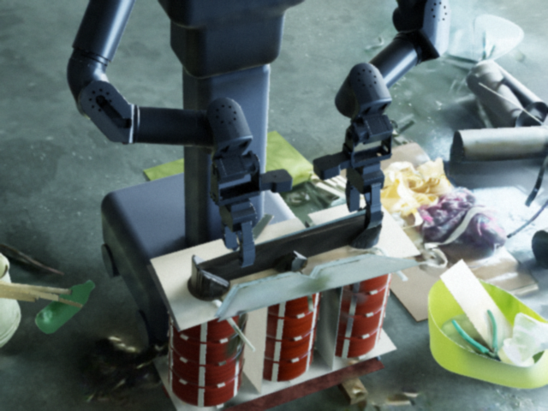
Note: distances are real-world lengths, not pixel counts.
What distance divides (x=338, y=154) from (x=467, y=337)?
0.799 metres

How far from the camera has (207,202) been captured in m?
2.611

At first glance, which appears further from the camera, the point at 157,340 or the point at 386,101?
the point at 157,340

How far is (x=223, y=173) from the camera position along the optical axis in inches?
85.08

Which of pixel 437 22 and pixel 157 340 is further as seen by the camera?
pixel 157 340

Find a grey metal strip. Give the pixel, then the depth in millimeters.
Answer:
(245, 299), 2315 millimeters

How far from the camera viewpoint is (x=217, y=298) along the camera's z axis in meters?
2.403

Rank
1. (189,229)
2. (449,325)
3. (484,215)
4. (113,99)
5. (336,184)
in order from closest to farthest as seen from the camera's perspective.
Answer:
(113,99)
(189,229)
(449,325)
(484,215)
(336,184)

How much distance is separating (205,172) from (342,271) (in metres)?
0.415

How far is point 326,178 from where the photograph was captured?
2289 millimetres

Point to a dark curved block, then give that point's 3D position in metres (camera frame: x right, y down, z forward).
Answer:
(207,286), at (-0.147, 0.180, 2.376)

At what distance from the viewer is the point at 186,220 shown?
2.762 metres

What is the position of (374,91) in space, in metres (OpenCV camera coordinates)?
(0.212, -0.241, 2.255)

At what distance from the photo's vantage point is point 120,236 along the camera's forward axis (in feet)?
9.362

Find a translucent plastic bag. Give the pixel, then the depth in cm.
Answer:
(523, 333), 274.9 cm

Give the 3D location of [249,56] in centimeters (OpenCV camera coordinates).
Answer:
(-5.4, -33.2, 237.5)

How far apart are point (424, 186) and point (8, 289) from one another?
1.372m

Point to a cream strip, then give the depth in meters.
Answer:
(464, 293), 2.891 meters

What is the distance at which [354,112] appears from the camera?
2.269 metres

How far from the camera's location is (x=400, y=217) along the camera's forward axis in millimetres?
3283

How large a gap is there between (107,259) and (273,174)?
2.945 ft
